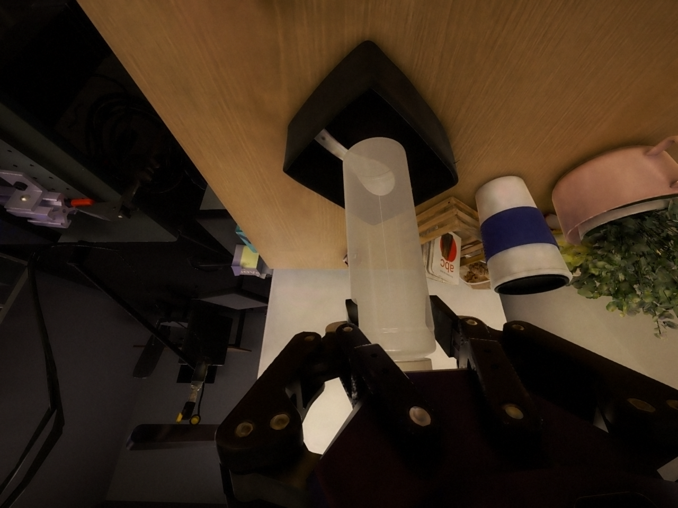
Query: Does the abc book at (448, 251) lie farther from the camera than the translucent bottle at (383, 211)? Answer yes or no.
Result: yes
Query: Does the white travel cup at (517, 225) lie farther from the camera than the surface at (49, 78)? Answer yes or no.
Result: no
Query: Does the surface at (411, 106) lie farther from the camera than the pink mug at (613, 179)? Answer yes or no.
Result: no
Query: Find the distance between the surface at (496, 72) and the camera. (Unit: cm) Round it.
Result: 24 cm from the camera.
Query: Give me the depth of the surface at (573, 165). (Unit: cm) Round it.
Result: 35 cm from the camera.
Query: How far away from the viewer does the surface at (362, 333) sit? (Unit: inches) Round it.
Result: The depth is 5 in.
